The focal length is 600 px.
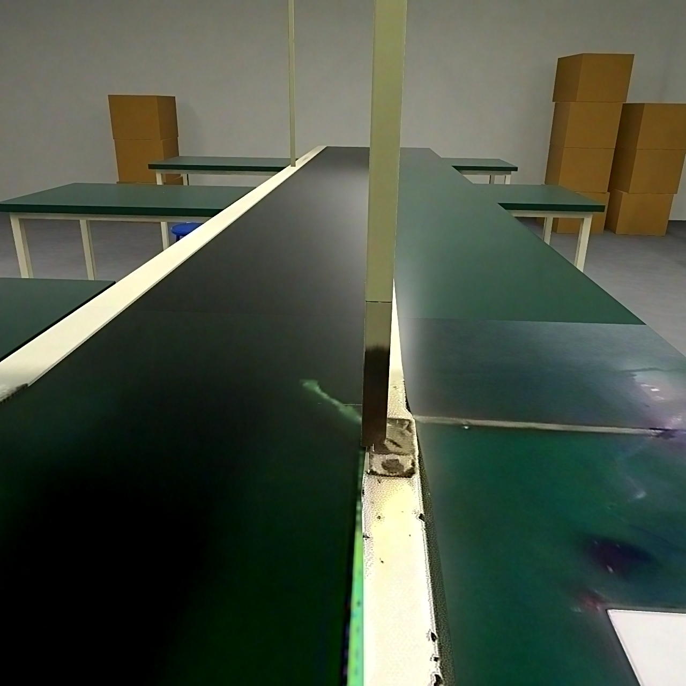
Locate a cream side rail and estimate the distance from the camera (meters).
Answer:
(419, 621), 0.414 meters

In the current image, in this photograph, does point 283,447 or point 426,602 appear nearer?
point 426,602

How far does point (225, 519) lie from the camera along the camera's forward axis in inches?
20.49

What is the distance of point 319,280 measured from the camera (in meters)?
1.236

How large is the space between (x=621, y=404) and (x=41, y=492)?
64.6 cm

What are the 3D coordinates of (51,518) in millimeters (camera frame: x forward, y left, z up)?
(518, 252, -152)

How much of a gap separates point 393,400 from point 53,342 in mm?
516

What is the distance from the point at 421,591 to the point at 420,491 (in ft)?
0.409

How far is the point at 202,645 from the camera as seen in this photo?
400mm

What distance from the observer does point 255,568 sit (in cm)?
46.6

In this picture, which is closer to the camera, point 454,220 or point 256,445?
point 256,445

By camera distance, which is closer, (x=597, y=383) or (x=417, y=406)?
(x=417, y=406)

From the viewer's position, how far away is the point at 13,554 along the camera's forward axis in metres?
0.477

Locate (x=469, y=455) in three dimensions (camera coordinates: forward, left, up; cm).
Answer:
(61.6, -13.0, -11.6)

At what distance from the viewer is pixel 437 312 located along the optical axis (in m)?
1.044

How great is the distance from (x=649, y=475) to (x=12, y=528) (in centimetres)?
58.7

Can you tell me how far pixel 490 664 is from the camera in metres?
0.386

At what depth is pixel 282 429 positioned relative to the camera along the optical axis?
0.667m
